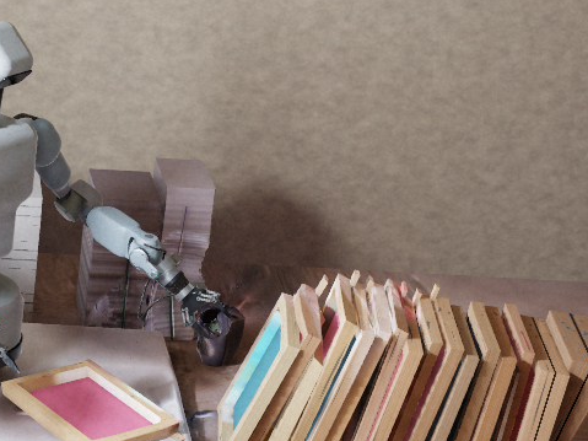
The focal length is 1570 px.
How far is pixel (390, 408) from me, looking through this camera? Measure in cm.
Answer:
Roughly 429 cm.
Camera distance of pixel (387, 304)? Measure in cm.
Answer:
It's about 445 cm away.
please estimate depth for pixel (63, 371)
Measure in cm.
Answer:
Its depth is about 456 cm.
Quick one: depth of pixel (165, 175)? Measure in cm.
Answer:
I'd say 500 cm.
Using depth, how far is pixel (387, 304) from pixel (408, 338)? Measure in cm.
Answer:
That's roughly 18 cm.
